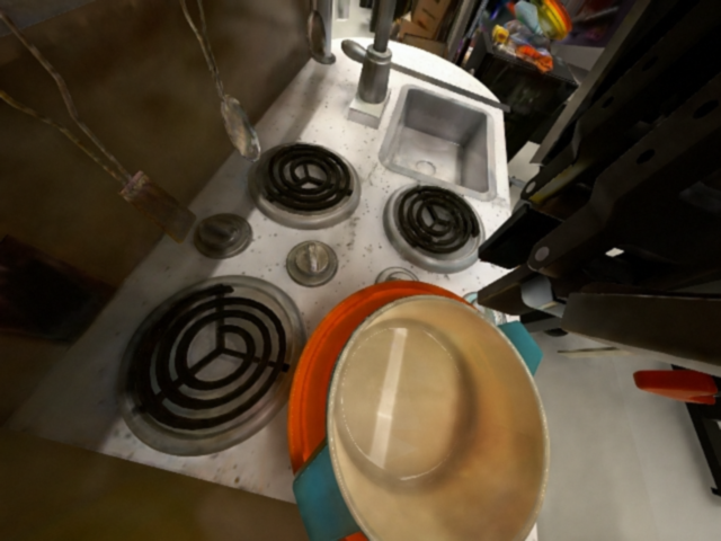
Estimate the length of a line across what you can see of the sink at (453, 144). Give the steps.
Actual size ≈ 18.7 cm
Edges: (388, 123), (495, 158)
Size in the image = sqrt((495 - 388)^2 + (158 - 123)^2) = 113 px
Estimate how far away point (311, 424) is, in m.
0.140
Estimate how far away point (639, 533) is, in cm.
65.6
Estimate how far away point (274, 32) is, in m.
0.280
